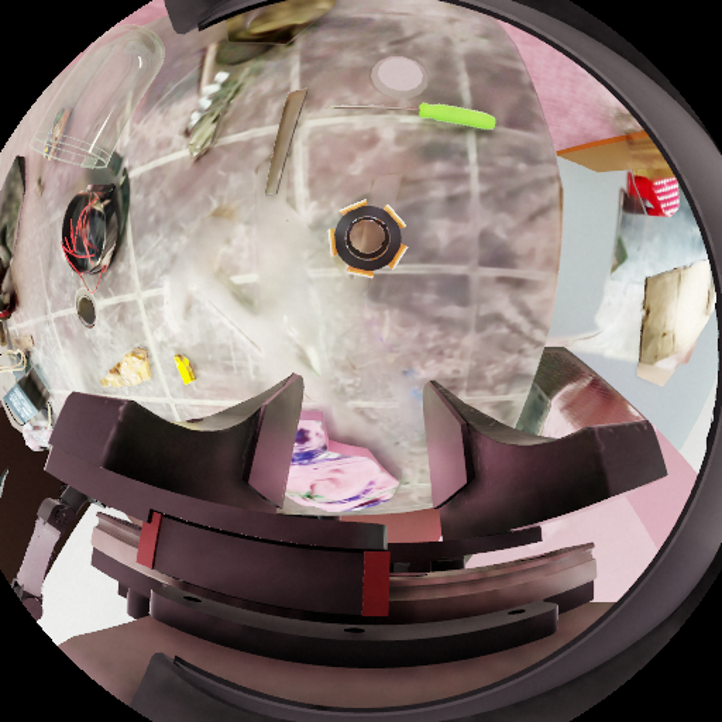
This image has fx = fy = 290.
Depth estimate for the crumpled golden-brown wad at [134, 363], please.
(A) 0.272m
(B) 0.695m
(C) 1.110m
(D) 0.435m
(A)
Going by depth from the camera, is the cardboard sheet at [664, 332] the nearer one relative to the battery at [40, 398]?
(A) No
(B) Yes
(A)
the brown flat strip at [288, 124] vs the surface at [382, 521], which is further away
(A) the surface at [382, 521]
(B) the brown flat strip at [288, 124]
(A)
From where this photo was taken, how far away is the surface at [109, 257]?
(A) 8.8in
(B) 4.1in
(A)
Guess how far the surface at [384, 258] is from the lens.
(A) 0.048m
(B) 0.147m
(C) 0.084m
(B)
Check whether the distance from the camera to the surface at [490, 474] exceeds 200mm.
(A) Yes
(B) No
(B)
